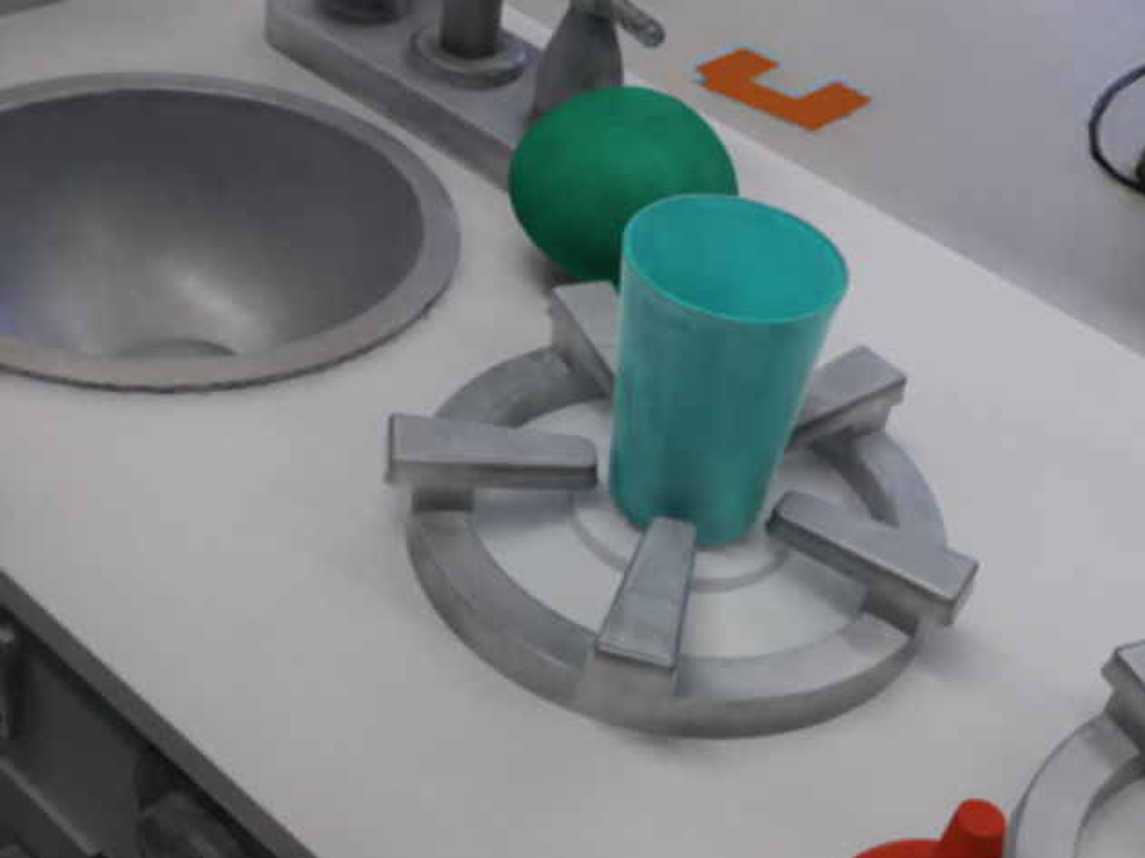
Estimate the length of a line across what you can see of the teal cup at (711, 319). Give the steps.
Physical size ~ 7.8 cm
Opposite edges: (634, 524), (757, 201)
Apparent size = sqrt((757 - 634)**2 + (524 - 201)**2) = 346 px
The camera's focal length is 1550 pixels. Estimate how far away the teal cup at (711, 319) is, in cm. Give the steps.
Distance from the camera = focal length * physical size / apparent size = 1550 * 7.8 / 346 = 34.9 cm
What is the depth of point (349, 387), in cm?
40.0
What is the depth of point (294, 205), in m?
0.51
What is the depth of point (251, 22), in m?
0.54
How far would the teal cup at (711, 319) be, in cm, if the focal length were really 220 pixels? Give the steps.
Distance from the camera = focal length * physical size / apparent size = 220 * 7.8 / 346 = 5.0 cm
